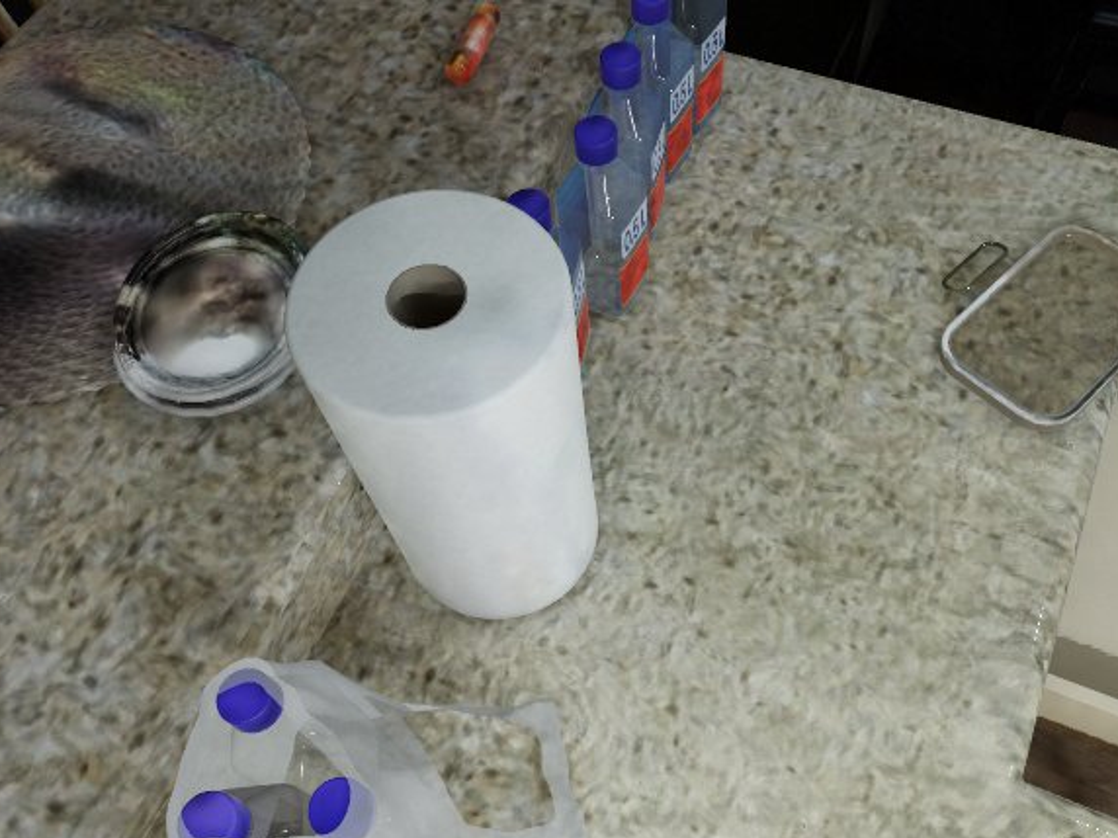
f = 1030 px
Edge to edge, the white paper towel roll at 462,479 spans 142mm.
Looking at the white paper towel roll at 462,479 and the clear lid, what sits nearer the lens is the white paper towel roll.
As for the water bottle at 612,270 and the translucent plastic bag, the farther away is the water bottle.
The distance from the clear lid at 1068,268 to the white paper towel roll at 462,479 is 568mm.
